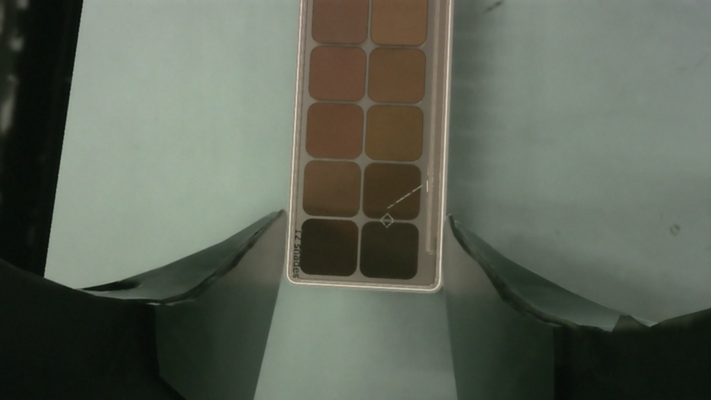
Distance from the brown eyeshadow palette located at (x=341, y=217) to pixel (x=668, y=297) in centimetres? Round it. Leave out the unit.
14
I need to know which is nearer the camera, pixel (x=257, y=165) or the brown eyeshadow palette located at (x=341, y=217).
brown eyeshadow palette located at (x=341, y=217)
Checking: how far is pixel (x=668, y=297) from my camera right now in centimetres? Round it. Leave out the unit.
17
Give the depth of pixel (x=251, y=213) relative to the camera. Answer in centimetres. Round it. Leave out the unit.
18
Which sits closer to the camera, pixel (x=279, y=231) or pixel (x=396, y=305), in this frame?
pixel (x=279, y=231)
